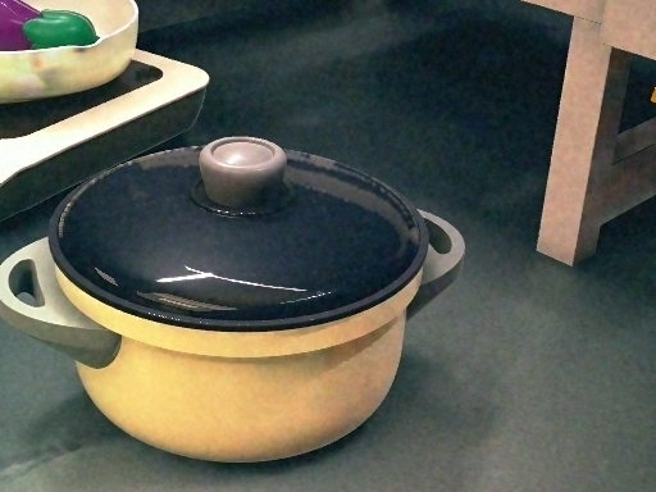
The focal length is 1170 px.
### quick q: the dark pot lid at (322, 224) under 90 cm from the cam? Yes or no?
yes

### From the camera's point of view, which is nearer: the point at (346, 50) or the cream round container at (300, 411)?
the cream round container at (300, 411)

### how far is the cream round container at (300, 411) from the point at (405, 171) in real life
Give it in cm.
23.4 cm

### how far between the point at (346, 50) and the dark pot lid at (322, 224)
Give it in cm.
37.0 cm

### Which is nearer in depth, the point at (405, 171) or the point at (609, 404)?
the point at (609, 404)

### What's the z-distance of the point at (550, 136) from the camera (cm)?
60.5 cm

